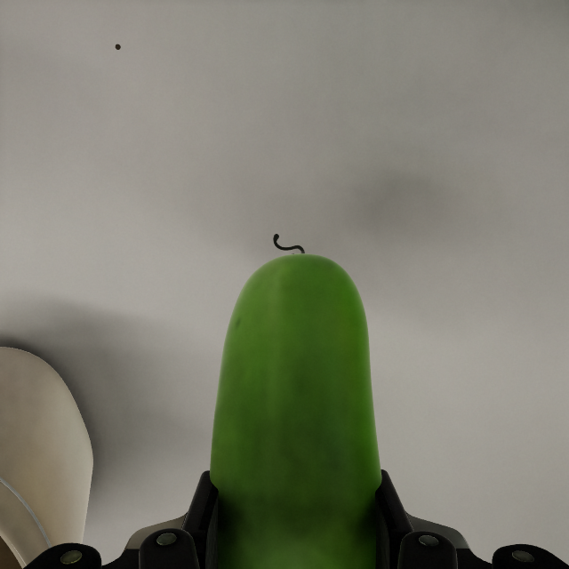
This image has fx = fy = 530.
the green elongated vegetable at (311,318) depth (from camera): 6.3 inches.
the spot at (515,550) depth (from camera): 4.4 inches.
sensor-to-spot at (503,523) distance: 17.0 inches.
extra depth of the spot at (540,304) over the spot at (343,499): 9.7 inches.
